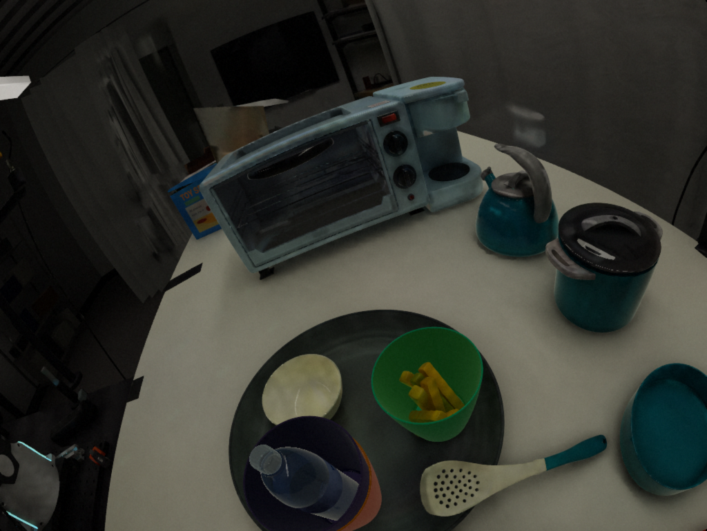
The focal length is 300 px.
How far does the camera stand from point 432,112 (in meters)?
0.399

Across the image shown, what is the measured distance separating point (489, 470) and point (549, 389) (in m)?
0.107

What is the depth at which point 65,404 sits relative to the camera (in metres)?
0.471

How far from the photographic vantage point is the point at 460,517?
142 mm

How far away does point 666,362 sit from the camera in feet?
0.556

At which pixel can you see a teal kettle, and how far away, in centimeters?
(538, 224), 32.5 centimeters

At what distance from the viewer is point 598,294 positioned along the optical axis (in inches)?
8.22

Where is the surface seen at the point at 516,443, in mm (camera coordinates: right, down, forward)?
(134, 146, 195)

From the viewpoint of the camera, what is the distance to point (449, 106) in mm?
399

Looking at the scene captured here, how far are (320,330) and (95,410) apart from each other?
1.870 ft

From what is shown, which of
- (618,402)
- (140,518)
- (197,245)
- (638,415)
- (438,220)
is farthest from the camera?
(197,245)

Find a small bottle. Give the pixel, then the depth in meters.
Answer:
(297, 471), 0.129 meters

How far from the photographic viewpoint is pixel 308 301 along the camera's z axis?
43.3 cm

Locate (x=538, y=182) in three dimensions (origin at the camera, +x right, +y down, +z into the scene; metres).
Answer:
(0.211, -0.094, 0.292)

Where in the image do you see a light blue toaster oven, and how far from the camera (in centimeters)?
(347, 173), 42.7 centimeters

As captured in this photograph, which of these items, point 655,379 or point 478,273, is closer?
point 655,379

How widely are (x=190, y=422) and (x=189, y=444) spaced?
0.113 feet

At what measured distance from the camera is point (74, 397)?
44.5 centimetres

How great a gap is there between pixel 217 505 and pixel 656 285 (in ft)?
1.788

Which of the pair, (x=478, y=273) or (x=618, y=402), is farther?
(x=478, y=273)
